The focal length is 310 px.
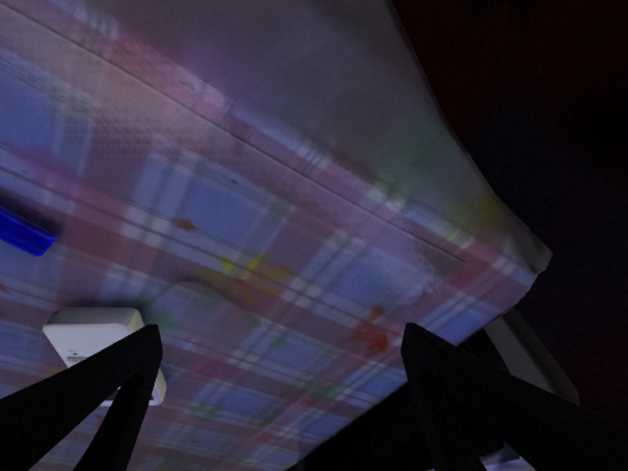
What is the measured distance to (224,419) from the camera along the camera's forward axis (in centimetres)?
33.2

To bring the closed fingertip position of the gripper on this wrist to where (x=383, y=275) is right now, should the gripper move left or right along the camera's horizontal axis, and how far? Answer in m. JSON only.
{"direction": "right", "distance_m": 0.059}

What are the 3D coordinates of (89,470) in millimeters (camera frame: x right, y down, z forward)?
(-58, 61, 78)

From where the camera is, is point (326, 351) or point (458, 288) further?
point (326, 351)

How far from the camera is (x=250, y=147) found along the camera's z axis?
0.16 m

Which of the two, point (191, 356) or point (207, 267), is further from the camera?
point (191, 356)

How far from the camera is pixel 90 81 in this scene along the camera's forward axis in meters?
0.13

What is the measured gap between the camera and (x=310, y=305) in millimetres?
232

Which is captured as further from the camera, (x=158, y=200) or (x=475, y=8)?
(x=475, y=8)

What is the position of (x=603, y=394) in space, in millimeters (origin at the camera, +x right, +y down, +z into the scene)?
(1227, 675, 1354)

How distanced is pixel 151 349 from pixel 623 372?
69.93 inches

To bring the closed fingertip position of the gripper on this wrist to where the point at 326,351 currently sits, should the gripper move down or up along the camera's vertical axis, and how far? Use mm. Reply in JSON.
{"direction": "down", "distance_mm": 63}

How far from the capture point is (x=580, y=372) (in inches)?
48.33

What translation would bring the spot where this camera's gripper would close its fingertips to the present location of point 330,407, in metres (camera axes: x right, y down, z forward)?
(0.027, 0.146, 0.217)

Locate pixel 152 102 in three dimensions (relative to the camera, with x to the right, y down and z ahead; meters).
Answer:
(-0.075, -0.062, 0.141)

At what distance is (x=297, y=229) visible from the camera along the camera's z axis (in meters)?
0.19

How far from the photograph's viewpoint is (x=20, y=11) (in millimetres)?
117

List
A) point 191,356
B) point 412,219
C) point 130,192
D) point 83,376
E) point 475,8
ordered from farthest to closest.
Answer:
point 475,8 > point 191,356 > point 412,219 > point 130,192 > point 83,376

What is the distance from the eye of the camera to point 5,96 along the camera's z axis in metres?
0.14

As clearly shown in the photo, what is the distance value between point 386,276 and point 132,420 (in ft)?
0.55

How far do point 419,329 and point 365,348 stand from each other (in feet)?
0.58

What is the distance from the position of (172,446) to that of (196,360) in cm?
19.1

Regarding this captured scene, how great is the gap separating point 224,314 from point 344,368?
125 mm

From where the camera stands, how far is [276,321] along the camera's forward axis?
0.797 ft

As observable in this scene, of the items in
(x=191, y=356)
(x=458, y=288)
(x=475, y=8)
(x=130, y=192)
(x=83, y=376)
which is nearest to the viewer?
(x=83, y=376)

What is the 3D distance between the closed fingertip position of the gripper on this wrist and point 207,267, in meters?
0.11

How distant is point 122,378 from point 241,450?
37.9 centimetres
